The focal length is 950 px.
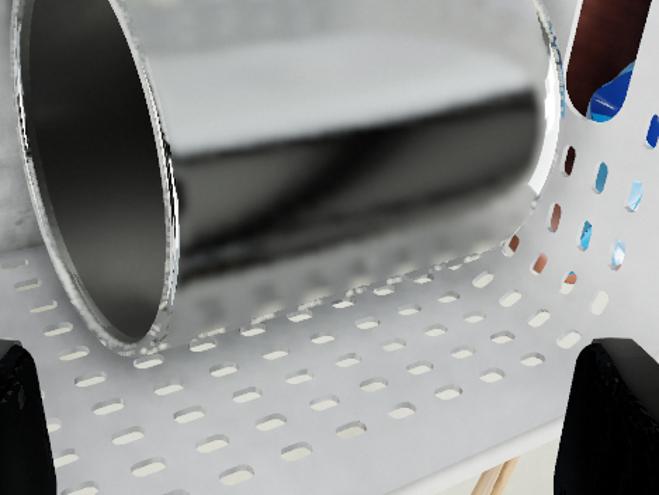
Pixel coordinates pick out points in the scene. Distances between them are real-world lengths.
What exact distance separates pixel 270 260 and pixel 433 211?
0.030 metres

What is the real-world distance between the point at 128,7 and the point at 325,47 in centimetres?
2.8

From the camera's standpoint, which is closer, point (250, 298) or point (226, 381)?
point (250, 298)

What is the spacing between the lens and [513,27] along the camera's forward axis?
0.505 feet

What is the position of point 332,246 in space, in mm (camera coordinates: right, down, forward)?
(0, 0, 143)

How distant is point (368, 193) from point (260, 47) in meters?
0.027

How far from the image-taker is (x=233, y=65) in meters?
0.127

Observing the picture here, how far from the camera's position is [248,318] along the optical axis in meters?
0.149

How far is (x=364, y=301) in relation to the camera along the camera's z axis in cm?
18.9

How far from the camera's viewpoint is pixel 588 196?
181mm

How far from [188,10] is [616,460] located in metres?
0.081

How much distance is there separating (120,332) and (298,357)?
0.033 m

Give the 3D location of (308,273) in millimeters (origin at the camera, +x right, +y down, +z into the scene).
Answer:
(-3, 4, 145)

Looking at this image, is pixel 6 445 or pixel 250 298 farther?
pixel 250 298

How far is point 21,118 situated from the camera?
173 mm

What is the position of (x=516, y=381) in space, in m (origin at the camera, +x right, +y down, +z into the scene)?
(0.034, 0.024, 0.174)

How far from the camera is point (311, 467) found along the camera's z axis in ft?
0.490

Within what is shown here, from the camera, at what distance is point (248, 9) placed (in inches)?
5.18

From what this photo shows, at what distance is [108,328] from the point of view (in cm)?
16.1

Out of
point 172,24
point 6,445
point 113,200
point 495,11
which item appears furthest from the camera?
point 113,200

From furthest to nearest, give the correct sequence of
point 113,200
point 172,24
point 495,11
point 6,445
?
point 113,200, point 495,11, point 172,24, point 6,445

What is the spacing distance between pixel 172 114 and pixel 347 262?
4.0 centimetres

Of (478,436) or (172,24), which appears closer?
(172,24)
